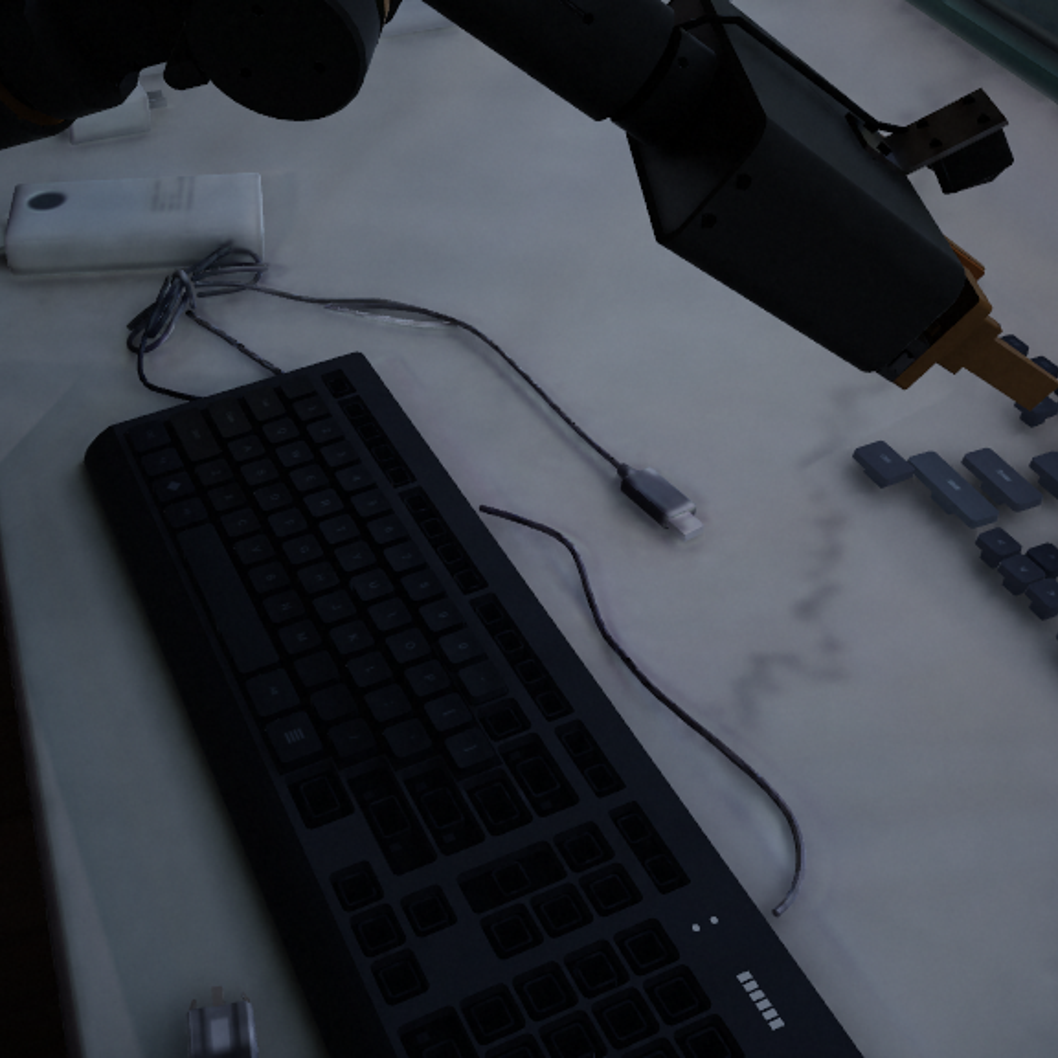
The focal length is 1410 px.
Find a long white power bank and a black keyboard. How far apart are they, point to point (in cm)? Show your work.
Long white power bank: pixel (45, 237), depth ≈ 80.2 cm
Black keyboard: pixel (531, 943), depth ≈ 47.9 cm
Offset in the image plane ≈ 39.2 cm
Depth offset = 80.2 - 47.9 = 32.3 cm
Straight-line distance = sqrt(offset in the image plane^2 + depth offset^2) = sqrt(39.2^2 + 32.3^2) = 50.8 cm
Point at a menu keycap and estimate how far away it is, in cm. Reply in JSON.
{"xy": [289, 742], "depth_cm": 53.8}
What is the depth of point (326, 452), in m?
0.662
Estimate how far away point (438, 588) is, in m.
0.593
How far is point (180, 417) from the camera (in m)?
0.688
